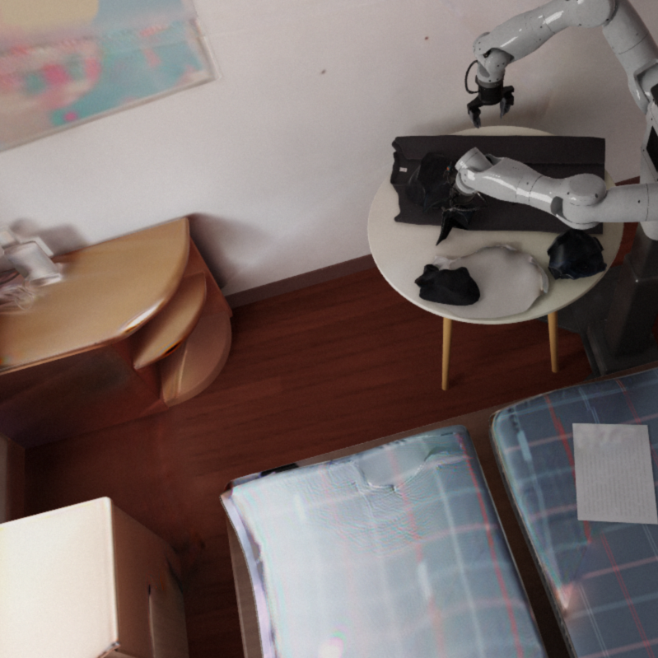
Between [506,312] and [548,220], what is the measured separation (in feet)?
1.23

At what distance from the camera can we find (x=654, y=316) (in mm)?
2482

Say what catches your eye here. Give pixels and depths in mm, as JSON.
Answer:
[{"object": "white printed paper sheet", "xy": [631, 489], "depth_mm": 2037}, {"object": "light grey cloth", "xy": [507, 294], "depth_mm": 2201}, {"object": "crumpled black cloth", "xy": [446, 291], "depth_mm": 2202}]

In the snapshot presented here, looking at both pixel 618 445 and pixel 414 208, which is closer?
pixel 618 445

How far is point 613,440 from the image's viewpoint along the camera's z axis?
212.0 cm

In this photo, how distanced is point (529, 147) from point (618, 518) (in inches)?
49.22

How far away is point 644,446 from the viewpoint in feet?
6.87

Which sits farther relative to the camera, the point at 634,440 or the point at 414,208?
the point at 414,208

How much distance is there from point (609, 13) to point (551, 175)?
645mm

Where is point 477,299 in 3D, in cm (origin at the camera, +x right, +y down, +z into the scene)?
(45.1, -8.9, 220.0)

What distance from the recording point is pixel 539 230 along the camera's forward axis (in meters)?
2.32

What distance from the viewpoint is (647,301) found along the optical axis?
2.40 metres

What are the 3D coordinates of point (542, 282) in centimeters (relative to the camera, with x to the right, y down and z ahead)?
(64.5, -14.1, 219.1)

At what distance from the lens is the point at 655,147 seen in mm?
1878

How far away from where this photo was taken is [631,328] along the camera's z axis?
8.302 ft

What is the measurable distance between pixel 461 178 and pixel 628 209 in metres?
0.45

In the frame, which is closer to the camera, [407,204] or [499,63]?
[499,63]

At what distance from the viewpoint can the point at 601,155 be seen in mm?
2416
